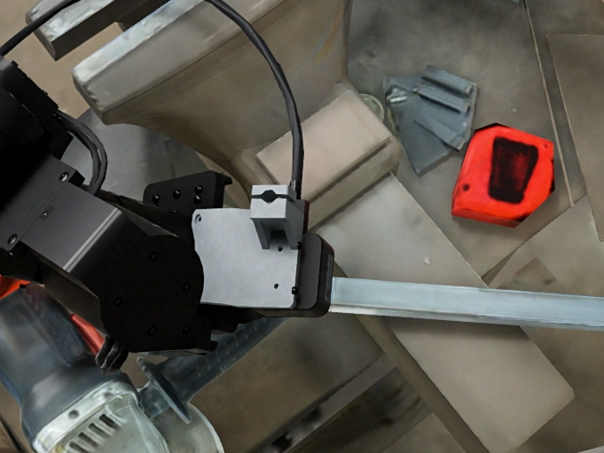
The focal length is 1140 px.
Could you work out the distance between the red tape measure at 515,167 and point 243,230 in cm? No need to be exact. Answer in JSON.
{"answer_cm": 29}
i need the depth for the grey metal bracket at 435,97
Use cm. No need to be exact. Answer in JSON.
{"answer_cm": 86}
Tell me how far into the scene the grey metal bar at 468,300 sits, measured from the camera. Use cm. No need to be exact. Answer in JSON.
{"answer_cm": 70}
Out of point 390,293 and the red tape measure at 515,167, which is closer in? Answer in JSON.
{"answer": "point 390,293"}
